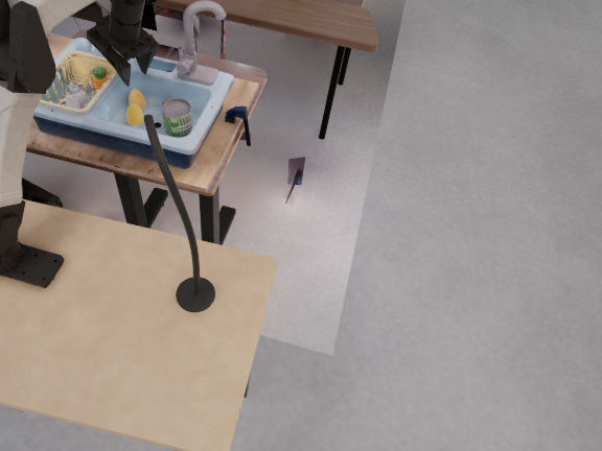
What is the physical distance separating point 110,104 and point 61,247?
1.065 ft

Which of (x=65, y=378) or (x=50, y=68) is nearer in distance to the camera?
(x=50, y=68)

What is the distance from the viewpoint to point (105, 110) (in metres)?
0.989

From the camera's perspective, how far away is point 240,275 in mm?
918

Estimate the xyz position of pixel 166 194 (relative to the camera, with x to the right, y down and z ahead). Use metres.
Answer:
(-0.512, -0.116, 1.776)

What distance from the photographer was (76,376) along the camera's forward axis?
0.760 meters

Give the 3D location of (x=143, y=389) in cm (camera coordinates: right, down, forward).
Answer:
(-25.8, 26.7, 76.2)

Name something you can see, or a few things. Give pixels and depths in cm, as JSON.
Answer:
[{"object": "faucet spout", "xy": [193, 7], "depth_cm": 94.8}, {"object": "clamp", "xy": [245, 136], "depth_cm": 113.8}, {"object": "yellow dish rack", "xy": [77, 64], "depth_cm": 104.6}]

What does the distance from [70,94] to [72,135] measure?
86mm

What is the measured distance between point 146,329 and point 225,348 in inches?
5.59

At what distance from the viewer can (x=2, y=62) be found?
0.673 meters

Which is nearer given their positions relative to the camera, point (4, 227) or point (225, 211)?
point (4, 227)

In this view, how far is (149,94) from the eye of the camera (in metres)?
1.077

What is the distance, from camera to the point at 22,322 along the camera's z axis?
801mm

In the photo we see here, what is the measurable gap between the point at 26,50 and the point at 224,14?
436mm

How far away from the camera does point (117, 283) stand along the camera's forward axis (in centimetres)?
87.1

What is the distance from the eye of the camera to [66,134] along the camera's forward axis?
3.259ft
